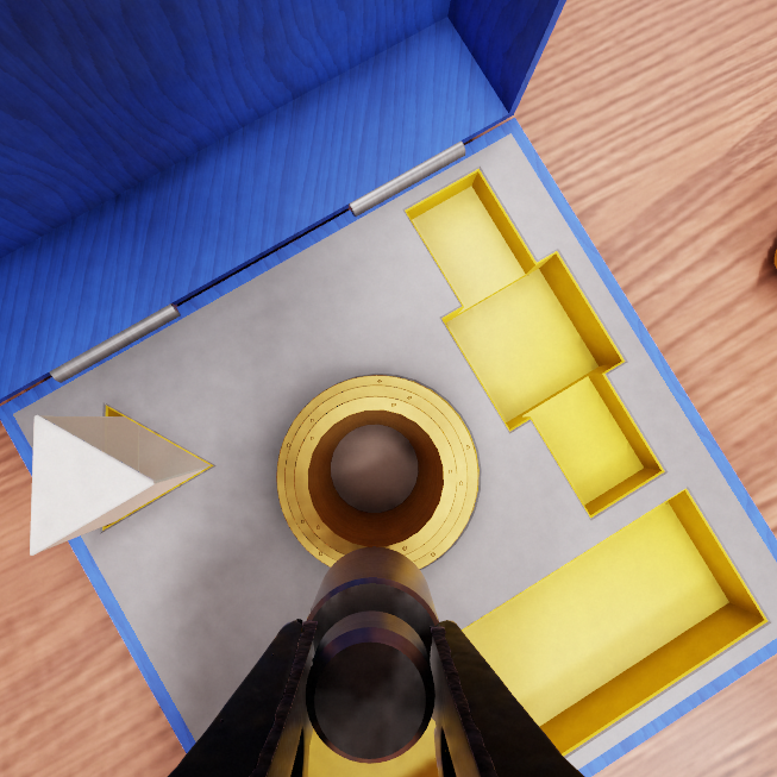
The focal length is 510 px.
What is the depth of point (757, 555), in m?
0.154
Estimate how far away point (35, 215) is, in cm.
14.2
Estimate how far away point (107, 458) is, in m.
0.116
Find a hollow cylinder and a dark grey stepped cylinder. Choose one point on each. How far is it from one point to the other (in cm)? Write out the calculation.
Hollow cylinder: pixel (355, 464), depth ≈ 16.2 cm
Dark grey stepped cylinder: pixel (388, 715), depth ≈ 7.3 cm
Offset across the image ≈ 2.4 cm
Depth offset = 16.2 - 7.3 = 8.9 cm
Distance = √(offset across the image² + depth offset²) = √(2.4² + 8.9²) = 9.2 cm
